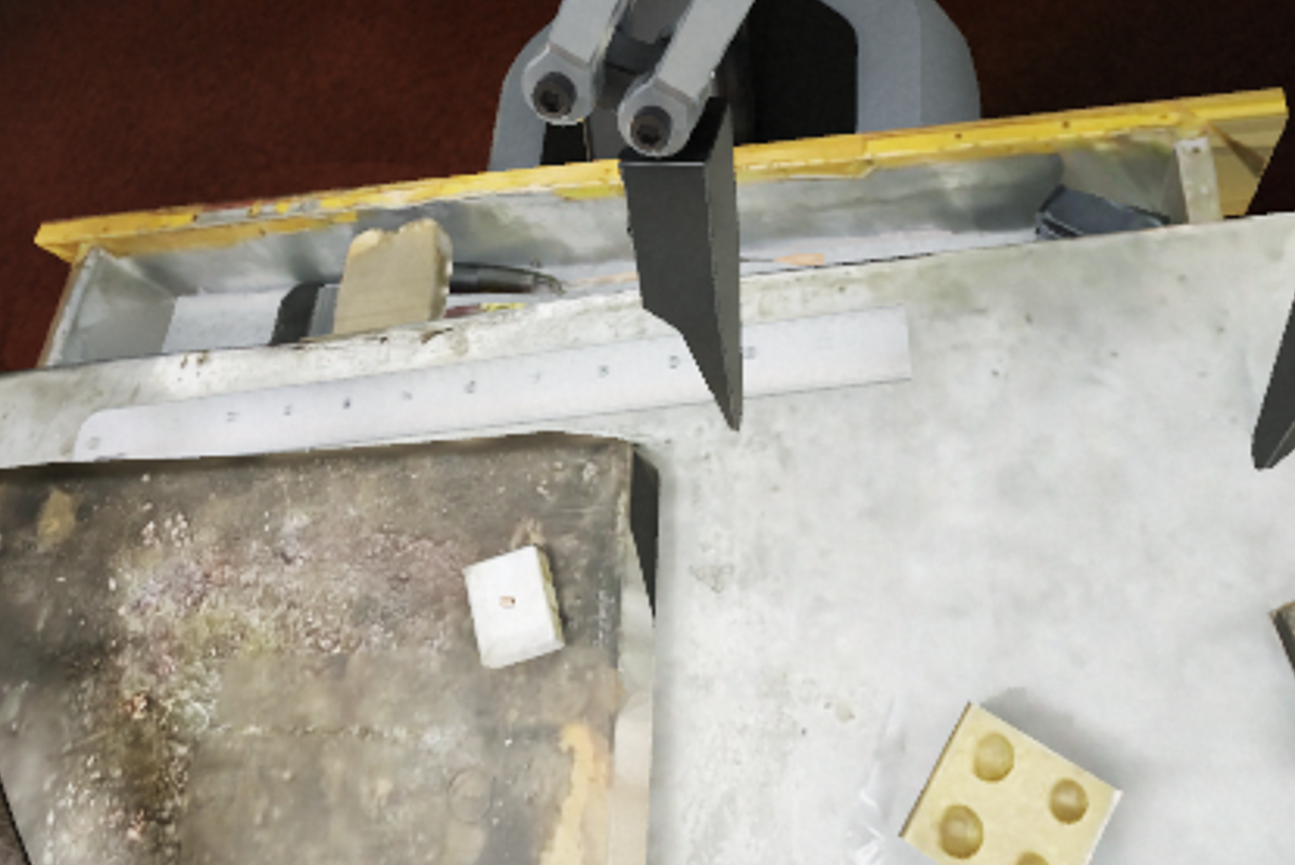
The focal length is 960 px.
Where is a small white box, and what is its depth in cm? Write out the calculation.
Location: (494, 641)
Edge pixels: (502, 552), (524, 658)
Span in the image = sqrt((524 - 502)^2 + (658 - 552)^2) = 108 px
Actual span ≈ 3.0 cm
Depth = focal length * actual span / span in the image = 960 * 3.0 / 108 = 26.7 cm
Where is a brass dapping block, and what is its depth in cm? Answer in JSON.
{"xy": [968, 807], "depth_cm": 22.3}
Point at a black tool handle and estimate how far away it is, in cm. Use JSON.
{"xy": [485, 276], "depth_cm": 61.7}
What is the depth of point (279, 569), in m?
0.31
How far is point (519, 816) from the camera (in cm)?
25.6
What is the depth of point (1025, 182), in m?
0.51
